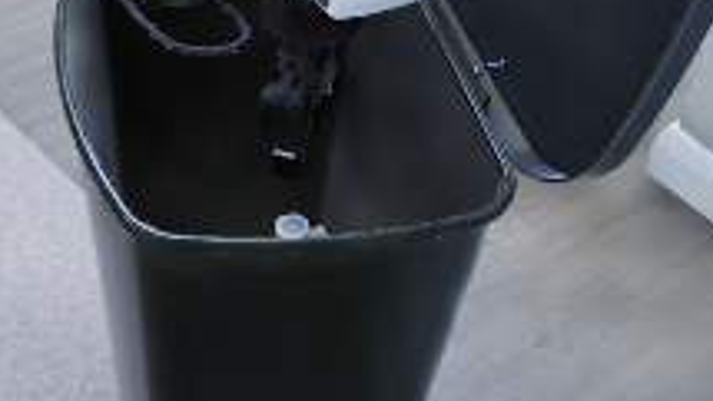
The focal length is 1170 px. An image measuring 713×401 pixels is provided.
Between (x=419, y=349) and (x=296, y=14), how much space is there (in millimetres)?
234

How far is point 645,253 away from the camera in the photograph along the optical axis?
1.495 meters

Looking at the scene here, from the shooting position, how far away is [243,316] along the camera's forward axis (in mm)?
699

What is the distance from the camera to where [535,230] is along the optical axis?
1.508 metres

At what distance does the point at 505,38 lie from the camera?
79.8cm

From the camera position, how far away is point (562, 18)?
28.97 inches

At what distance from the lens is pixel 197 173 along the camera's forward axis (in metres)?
1.098

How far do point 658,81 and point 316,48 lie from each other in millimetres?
270

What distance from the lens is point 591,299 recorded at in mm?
1434

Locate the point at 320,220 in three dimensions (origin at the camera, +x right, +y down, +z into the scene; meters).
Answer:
(-0.036, 0.019, 1.130)

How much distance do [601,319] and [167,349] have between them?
2.617 feet

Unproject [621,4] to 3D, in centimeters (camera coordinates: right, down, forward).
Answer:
(14.9, -11.2, 67.9)

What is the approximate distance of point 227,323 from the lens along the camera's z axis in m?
0.703

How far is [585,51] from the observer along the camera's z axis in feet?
2.335

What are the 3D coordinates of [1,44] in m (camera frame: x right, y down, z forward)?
(-0.532, -0.233, 1.693)
